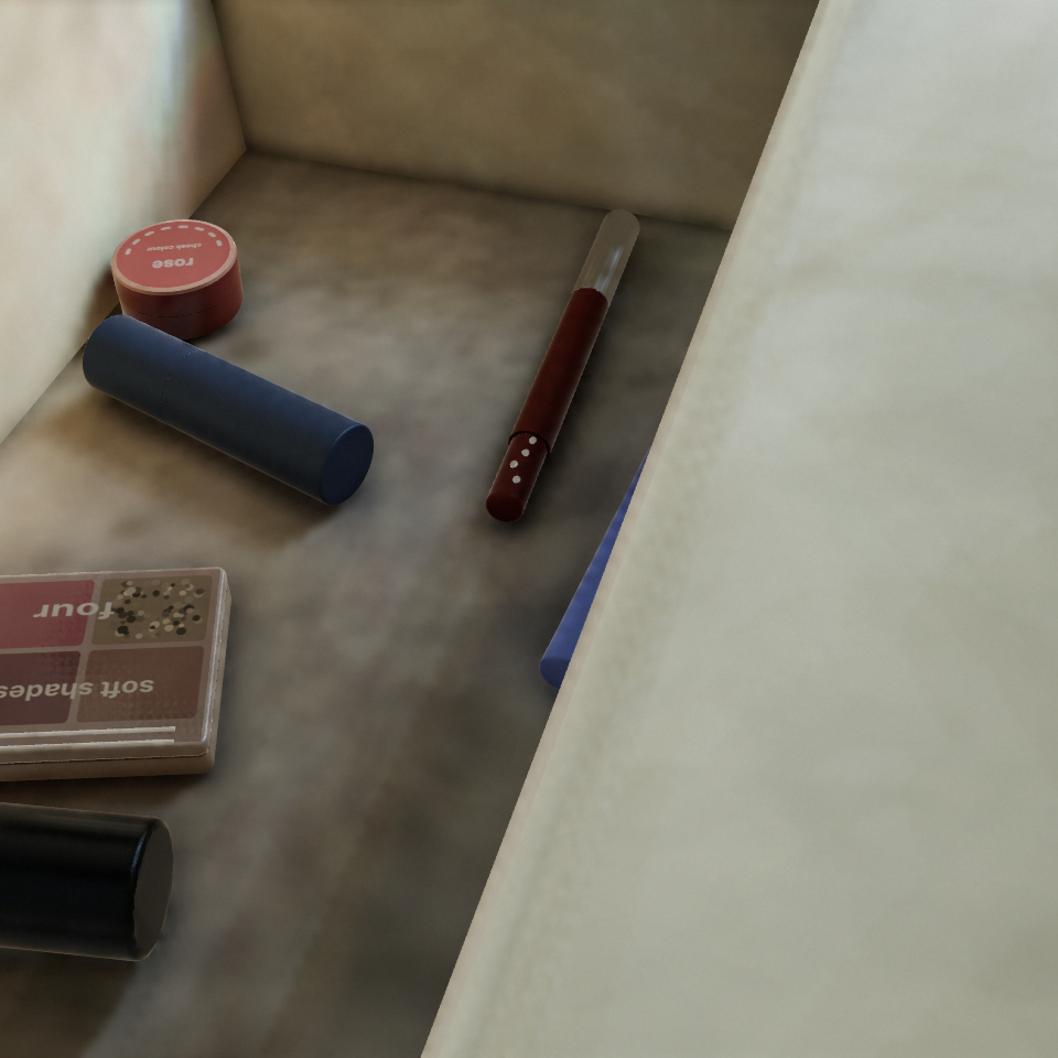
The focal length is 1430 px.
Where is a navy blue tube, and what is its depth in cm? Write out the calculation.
Location: (127, 363)
Opposite edges: (119, 400), (154, 328)
Apparent size = sqrt((154 - 119)^2 + (400 - 328)^2) = 80 px
Actual size ≈ 2.2 cm
Depth = focal length * actual size / apparent size = 1430 * 2.2 / 80 = 39.3 cm
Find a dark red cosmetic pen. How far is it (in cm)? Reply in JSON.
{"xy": [593, 308], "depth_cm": 40.3}
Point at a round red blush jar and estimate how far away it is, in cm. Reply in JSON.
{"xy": [229, 305], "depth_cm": 41.8}
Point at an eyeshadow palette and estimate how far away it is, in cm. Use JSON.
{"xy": [14, 681], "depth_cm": 31.7}
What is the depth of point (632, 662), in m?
0.165
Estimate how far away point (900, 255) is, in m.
0.217
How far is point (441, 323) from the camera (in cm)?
41.9
